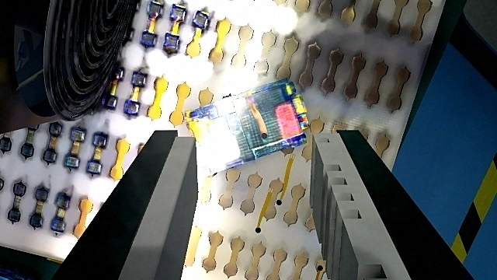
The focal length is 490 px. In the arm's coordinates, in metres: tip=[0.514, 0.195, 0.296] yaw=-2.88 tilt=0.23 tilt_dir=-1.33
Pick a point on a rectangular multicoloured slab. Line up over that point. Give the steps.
Rectangular multicoloured slab: at (219, 130)
Going straight down, the gripper lands at: (250, 95)
Offset right in the image ≈ -0.020 m
Offset up in the image ≈ -0.023 m
Image right, in the arm's axes = (cos(yaw), sin(yaw)) = (cos(-2.88), sin(-2.88)) = (-0.966, -0.259)
Image up, in the arm's axes = (-sin(yaw), cos(yaw)) = (0.259, -0.966)
Move = offset right × image right + offset up × image up = -0.020 × (-0.966, -0.259) + (-0.023) × (0.259, -0.966) = (0.013, 0.027) m
Target = tip + move = (0.514, 0.195) + (0.013, 0.027) = (0.527, 0.222) m
Distance to move = √(0.013² + 0.027²) = 0.030 m
Lined up already (within 0.02 m)? 0.030 ≥ 0.02, so no
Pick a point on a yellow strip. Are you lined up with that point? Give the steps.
Yellow strip: at (270, 192)
Going straight down, the gripper lands at: (250, 95)
Offset right in the image ≈ 0.014 m
Offset up in the image ≈ -0.065 m
Image right, in the arm's axes = (cos(yaw), sin(yaw)) = (cos(-2.88), sin(-2.88)) = (-0.966, -0.259)
Image up, in the arm's axes = (-sin(yaw), cos(yaw)) = (0.259, -0.966)
Move = offset right × image right + offset up × image up = 0.014 × (-0.966, -0.259) + (-0.065) × (0.259, -0.966) = (-0.030, 0.059) m
Target = tip + move = (0.514, 0.195) + (-0.030, 0.059) = (0.484, 0.254) m
Distance to move = √((-0.030)² + 0.059²) = 0.066 m
Lined up (within 0.02 m)? 0.066 ≥ 0.02, so no
